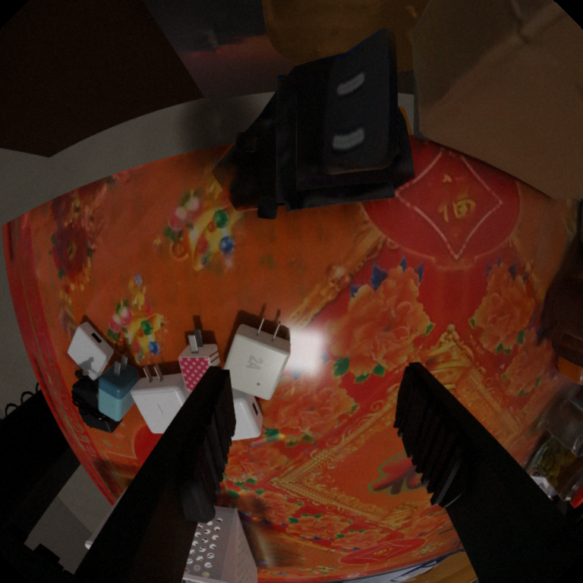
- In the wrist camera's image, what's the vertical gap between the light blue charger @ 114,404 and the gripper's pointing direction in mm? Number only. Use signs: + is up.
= -90
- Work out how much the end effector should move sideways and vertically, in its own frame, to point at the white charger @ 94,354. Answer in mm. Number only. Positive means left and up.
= (202, -52)
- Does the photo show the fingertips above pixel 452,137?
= no
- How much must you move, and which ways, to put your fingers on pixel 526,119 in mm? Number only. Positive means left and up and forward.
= (-129, 134, 34)
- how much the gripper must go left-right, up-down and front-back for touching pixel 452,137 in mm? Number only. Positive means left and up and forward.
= (-117, 137, 105)
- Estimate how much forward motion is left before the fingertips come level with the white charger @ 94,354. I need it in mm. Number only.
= 114
